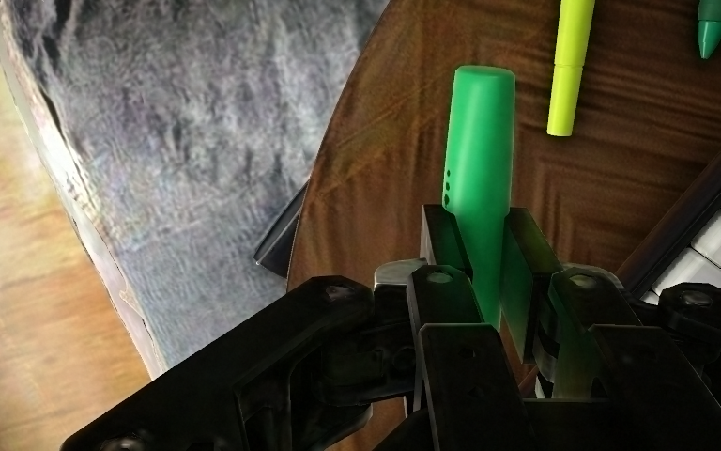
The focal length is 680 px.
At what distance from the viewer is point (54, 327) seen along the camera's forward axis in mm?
1303

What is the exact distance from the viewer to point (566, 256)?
10.12 inches

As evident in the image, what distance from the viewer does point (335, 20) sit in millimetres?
676

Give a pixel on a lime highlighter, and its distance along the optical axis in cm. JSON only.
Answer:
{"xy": [576, 20], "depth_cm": 22.2}

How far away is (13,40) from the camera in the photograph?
0.769m

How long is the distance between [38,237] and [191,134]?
26.87 inches

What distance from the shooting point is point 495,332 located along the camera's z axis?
4.02 inches

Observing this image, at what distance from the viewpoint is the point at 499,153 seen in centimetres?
15.3

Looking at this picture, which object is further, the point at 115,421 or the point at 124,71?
the point at 124,71

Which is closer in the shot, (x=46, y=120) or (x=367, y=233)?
(x=367, y=233)

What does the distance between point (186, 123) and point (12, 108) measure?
2.089ft

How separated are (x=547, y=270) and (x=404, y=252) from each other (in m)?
0.124

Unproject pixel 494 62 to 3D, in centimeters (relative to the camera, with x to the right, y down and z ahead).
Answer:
(4.7, -5.7, 23.8)

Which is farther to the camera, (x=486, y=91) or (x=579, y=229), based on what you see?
(x=579, y=229)

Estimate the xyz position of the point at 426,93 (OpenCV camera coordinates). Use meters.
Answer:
(0.023, -0.047, 0.241)

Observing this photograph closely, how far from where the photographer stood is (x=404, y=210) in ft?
0.830

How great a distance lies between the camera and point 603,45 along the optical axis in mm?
235

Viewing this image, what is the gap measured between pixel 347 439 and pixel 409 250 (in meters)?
0.085
